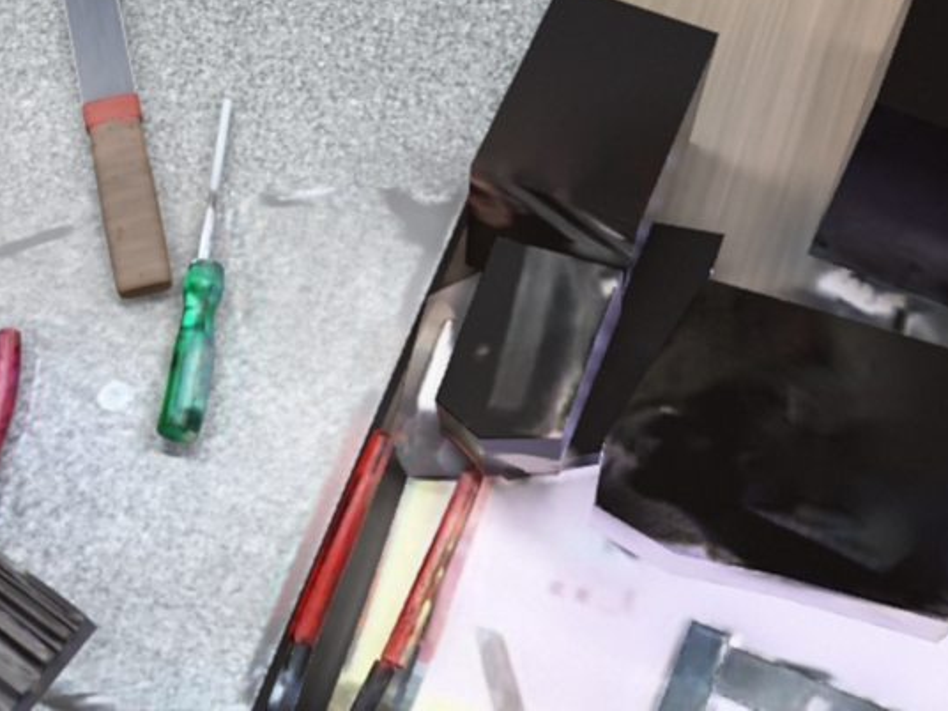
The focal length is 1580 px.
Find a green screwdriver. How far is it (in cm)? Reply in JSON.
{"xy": [191, 389], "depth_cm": 75.5}
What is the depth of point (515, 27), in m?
0.876
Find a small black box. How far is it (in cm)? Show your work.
Pixel: (584, 319)
Opposite edges: (504, 478), (659, 14)
Apparent size = sqrt((659 - 504)^2 + (478 - 14)^2) = 489 px
Real size: about 24.1 cm
Depth = focal length * real size / apparent size = 1580 * 24.1 / 489 = 77.9 cm
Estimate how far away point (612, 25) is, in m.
0.791
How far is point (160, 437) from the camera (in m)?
0.764
